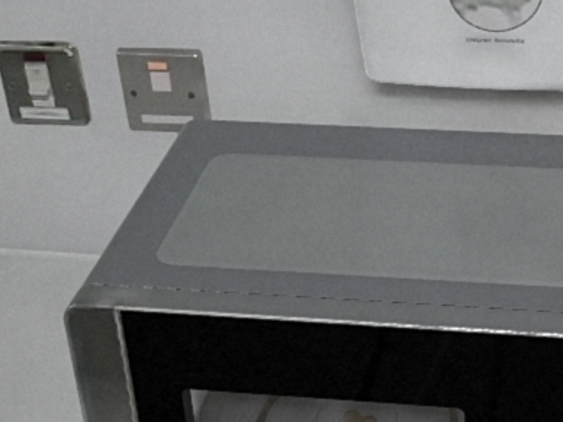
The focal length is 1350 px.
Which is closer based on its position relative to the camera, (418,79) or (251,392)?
(251,392)

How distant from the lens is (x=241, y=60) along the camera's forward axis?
1.308 metres

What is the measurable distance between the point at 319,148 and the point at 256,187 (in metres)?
0.081

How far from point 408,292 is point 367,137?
24.0 centimetres

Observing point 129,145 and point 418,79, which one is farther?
point 129,145

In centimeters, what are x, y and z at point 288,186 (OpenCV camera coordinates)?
(0.5, -1.9, 106.0)

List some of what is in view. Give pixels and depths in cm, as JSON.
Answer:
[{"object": "silver microwave", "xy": [453, 344], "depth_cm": 88.3}]

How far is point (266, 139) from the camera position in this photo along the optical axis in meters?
1.135

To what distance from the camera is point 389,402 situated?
3.015 feet

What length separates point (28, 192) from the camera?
1.452m

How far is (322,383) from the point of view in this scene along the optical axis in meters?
0.923

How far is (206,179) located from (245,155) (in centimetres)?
4.7

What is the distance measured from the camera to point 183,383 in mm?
951

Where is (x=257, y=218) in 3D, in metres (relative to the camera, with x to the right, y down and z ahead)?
(-0.018, 0.006, 1.019)

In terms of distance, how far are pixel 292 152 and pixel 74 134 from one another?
0.363m

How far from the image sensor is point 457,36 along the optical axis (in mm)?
1102

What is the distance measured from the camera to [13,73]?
4.497ft

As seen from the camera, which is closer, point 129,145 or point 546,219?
point 546,219
